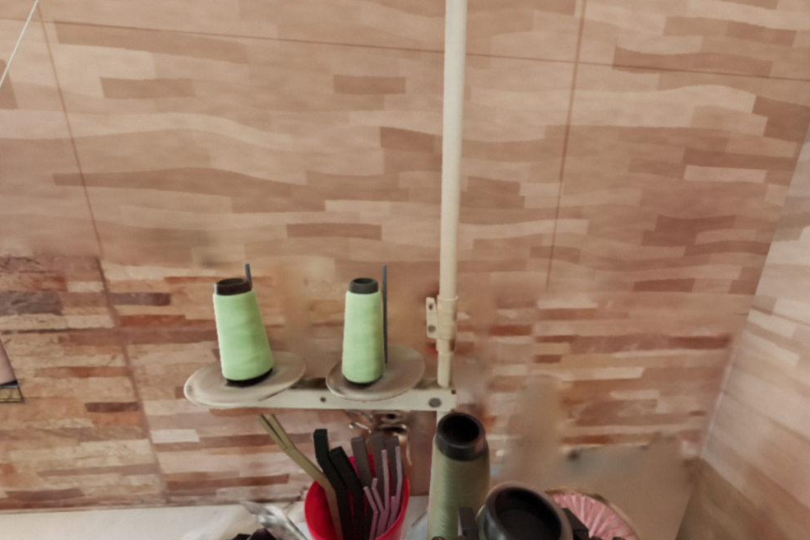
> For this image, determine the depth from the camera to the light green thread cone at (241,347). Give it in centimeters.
It's roughly 32.9 centimeters from the lens.
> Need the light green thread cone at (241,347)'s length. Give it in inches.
About 4.7 inches.
